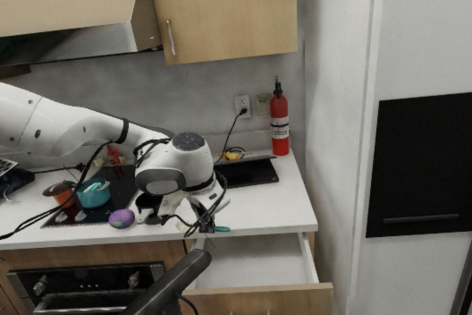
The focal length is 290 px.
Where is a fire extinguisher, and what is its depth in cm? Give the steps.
Location: (282, 148)
Edges: (278, 81), (280, 155)
Apparent size = √((280 − 278)² + (155 − 81)²) = 74 px
True size ≈ 35.0 cm
Depth = focal length × true size / apparent size = 290 × 35.0 / 74 = 137.2 cm
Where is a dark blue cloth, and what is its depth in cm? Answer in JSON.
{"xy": [21, 175], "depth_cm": 134.9}
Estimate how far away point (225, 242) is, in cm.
111.9
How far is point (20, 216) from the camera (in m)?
1.149
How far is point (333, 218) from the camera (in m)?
0.999
